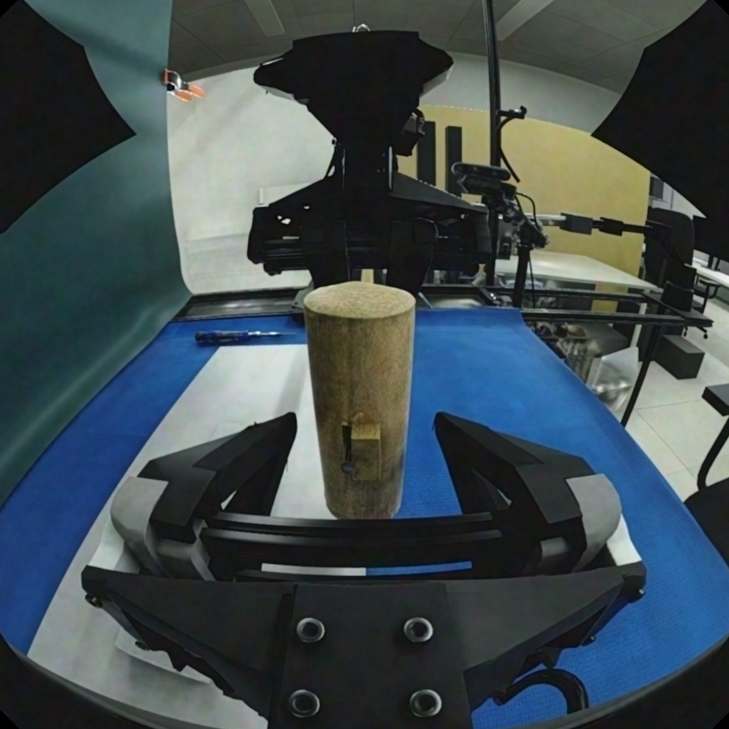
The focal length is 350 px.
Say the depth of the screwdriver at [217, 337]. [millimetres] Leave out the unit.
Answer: 534
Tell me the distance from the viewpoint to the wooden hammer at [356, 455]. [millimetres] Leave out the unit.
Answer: 133
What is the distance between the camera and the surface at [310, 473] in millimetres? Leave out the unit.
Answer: 270
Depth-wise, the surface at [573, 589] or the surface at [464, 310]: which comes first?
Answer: surface at [573, 589]
